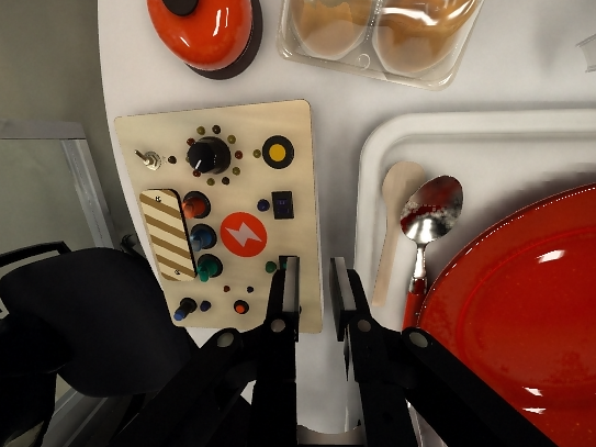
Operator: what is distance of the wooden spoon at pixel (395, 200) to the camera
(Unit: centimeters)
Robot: Its depth is about 18.5 centimeters.
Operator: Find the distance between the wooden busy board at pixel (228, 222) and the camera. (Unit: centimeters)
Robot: Roughly 19.1 centimeters from the viewpoint.
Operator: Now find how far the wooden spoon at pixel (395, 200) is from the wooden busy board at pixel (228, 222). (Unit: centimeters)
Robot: Approximately 13.5 centimeters.
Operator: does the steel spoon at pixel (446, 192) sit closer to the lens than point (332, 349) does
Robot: yes
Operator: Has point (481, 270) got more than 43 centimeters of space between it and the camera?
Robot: no
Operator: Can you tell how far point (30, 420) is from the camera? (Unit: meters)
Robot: The camera is 0.676 meters from point (30, 420).
